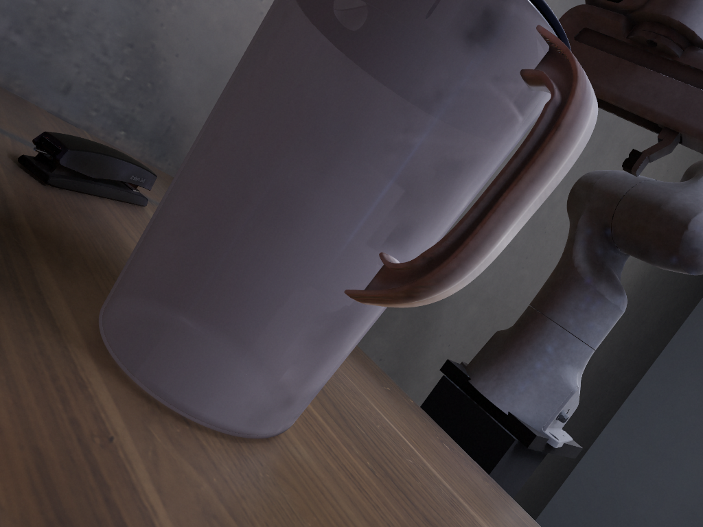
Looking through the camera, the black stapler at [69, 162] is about 51.9 cm away.
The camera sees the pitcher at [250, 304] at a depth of 29.0 cm.
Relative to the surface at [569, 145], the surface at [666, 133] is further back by 27.1 cm.
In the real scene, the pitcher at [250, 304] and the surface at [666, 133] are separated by 43.4 cm, point to point.
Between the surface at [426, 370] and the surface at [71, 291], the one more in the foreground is the surface at [71, 291].
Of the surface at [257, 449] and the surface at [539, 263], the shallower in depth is the surface at [257, 449].
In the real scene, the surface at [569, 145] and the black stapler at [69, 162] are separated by 42.7 cm, point to point.
